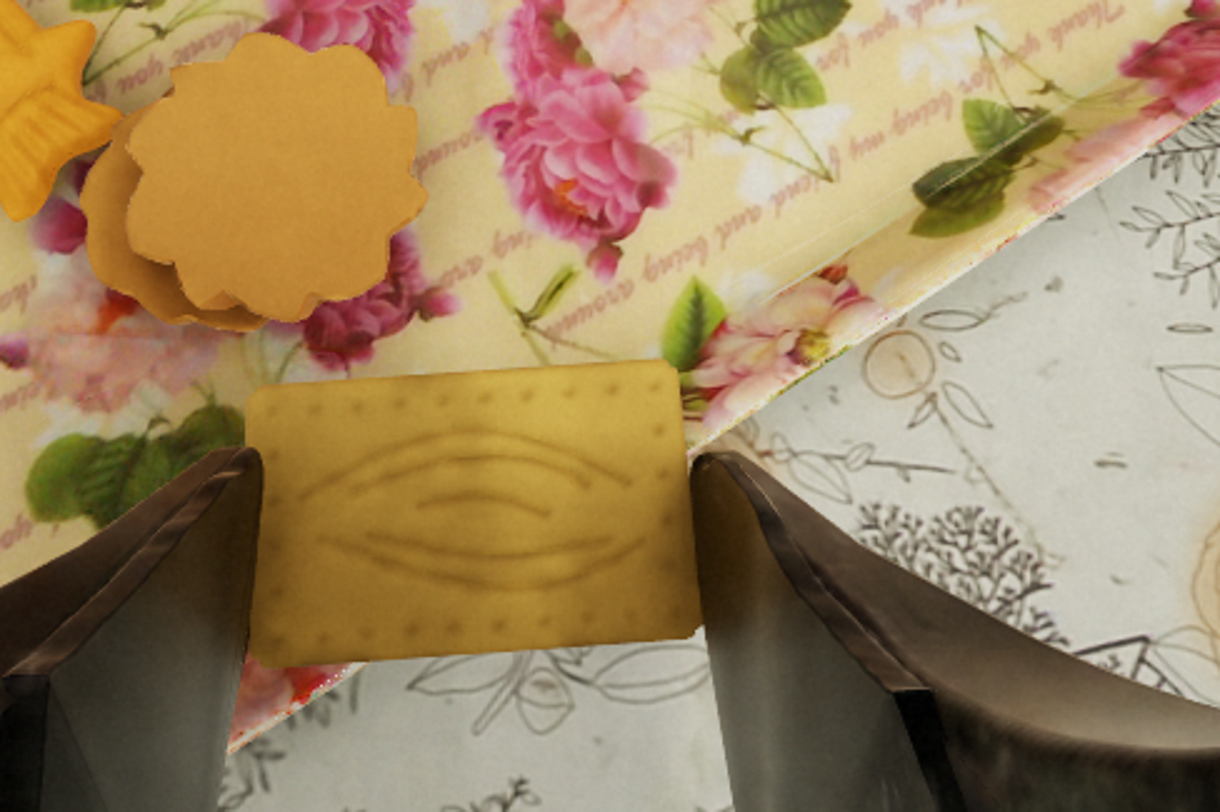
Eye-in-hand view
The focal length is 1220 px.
### Teleop here, how wide is the flower shaped biscuit at [301, 223] so I can set the jaws, in millimetres?
About 40 mm

### Give your best guess for how wide the yellow rectangular biscuit at [513, 555] is. (in millimetres)
About 33 mm

### What's the span of the yellow rectangular biscuit at [513, 555] along its longest direction, in millimetres?
About 51 mm

